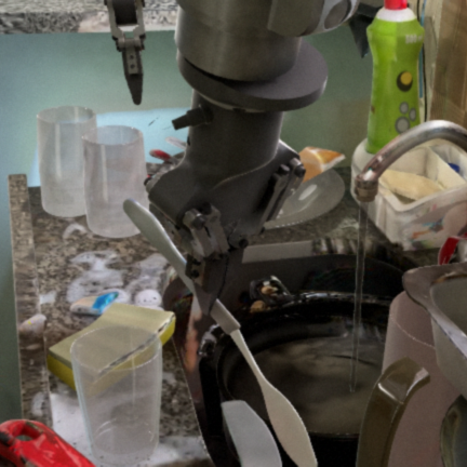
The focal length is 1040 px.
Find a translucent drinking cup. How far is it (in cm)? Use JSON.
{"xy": [114, 434], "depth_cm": 79.1}
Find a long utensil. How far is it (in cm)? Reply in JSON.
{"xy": [290, 441], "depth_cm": 62.2}
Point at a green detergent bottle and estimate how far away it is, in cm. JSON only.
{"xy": [394, 50], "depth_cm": 124.6}
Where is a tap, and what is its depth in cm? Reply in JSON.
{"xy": [386, 155], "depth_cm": 92.0}
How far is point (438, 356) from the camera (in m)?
0.771
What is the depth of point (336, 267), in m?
1.231
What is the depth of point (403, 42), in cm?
124.1
